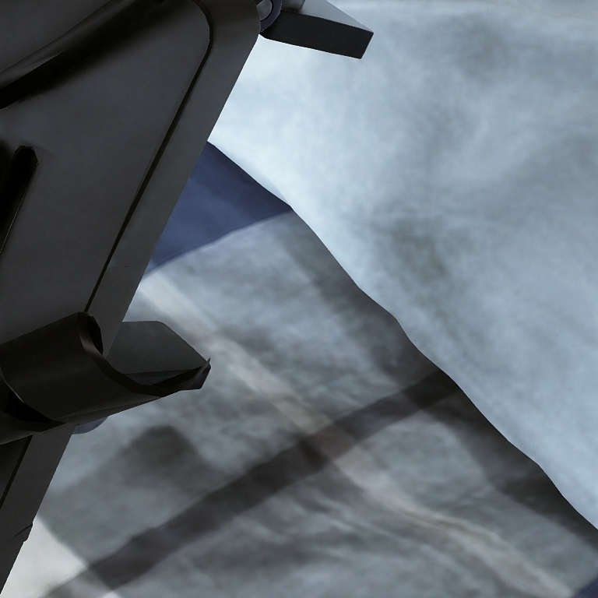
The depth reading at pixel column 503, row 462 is 0.425 m.
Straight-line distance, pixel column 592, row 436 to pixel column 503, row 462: 0.047 m.
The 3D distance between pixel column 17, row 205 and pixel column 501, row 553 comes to 0.229 m.
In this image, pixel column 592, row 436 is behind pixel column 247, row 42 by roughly 0.195 m.
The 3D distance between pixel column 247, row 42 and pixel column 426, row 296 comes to 0.235 m.
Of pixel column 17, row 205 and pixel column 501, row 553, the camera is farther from pixel column 501, row 553.
